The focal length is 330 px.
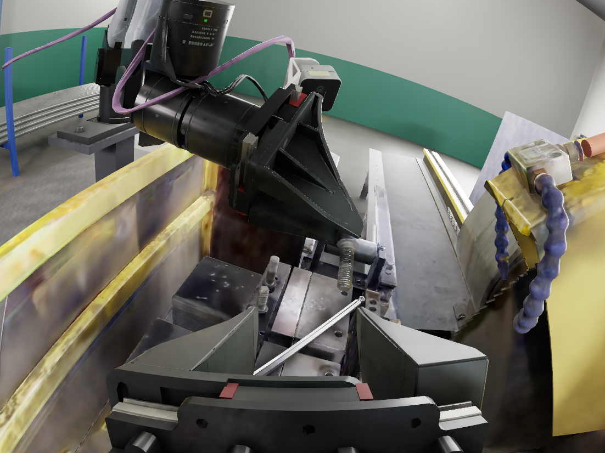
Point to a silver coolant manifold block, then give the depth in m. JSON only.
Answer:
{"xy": [556, 163], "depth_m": 0.170}

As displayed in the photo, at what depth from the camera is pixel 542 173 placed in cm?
17.2

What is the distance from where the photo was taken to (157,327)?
30.1cm

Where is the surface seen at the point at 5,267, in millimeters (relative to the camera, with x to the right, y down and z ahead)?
(-249, 32, 194)

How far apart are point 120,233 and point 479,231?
1.771ft

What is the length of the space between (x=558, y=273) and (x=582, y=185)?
0.065 metres

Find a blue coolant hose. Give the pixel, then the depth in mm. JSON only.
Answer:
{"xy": [556, 213], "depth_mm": 151}

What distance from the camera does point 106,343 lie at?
1.366 ft

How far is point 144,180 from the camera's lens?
40.3 centimetres

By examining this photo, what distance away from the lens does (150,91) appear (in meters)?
0.229

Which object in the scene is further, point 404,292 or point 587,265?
point 404,292

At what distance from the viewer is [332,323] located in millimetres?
334

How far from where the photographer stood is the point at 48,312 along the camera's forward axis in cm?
28.3

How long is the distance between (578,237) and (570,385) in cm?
18.6

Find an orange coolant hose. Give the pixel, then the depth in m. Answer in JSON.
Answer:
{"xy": [593, 149], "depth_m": 0.167}

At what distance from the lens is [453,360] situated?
0.070m

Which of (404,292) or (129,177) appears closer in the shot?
(129,177)

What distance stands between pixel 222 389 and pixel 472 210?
55.9 cm

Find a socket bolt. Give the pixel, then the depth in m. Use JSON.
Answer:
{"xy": [346, 265], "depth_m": 0.210}

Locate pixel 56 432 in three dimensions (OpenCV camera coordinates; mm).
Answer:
(-336, 275, 293)

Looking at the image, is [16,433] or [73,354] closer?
[16,433]
